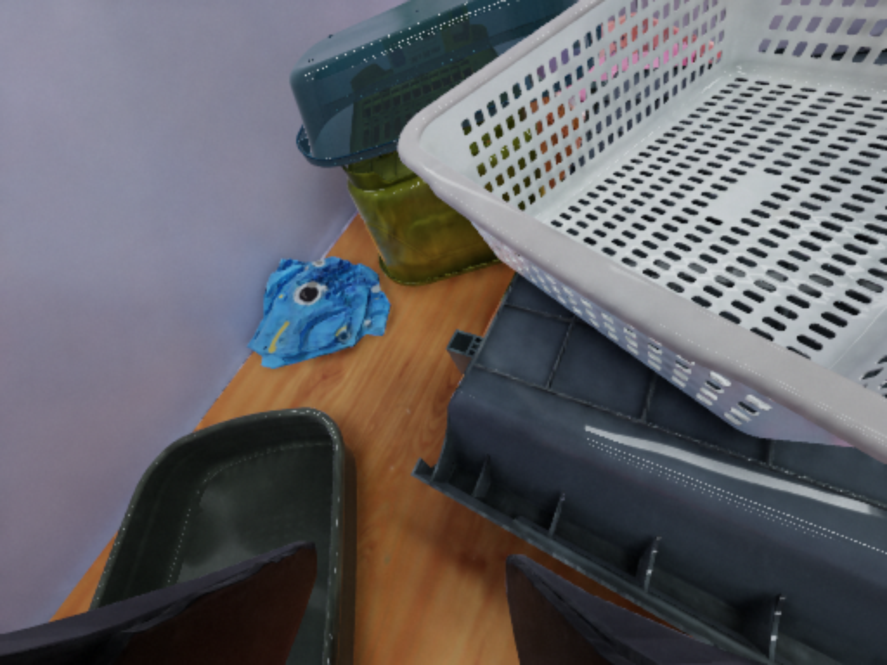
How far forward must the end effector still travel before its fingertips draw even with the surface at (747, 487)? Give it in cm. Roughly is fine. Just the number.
5
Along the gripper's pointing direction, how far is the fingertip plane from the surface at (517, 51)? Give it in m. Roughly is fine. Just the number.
0.18
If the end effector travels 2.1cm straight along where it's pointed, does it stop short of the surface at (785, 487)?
Yes.
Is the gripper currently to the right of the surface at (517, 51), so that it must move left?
No.
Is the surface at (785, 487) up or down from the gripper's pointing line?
down
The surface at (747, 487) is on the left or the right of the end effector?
right
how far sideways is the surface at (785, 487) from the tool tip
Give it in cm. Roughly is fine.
16 right
